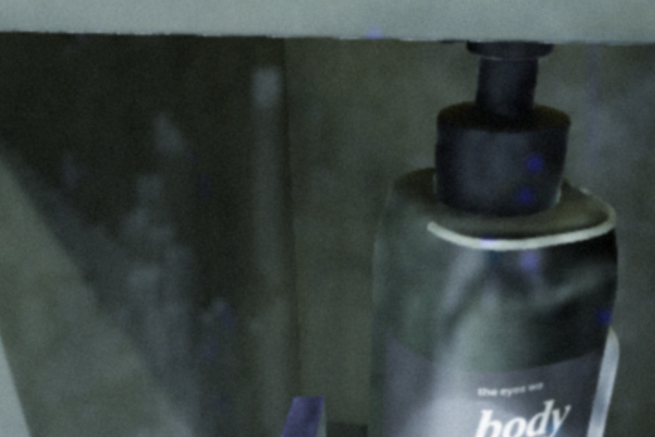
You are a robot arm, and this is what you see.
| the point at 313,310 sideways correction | Left by 6 cm |
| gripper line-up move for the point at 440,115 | Left by 2 cm, up by 7 cm |
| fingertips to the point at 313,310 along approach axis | 17 cm |
